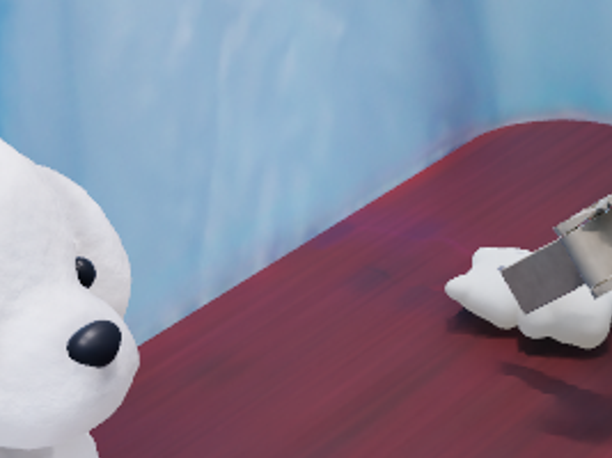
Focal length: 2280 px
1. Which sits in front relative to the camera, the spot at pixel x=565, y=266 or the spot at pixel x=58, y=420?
The spot at pixel x=58, y=420.
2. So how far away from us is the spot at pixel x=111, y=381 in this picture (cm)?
Approx. 67 cm.
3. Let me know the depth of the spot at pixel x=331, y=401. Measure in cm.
Approx. 92 cm.
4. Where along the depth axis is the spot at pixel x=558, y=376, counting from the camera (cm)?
Approx. 93 cm.
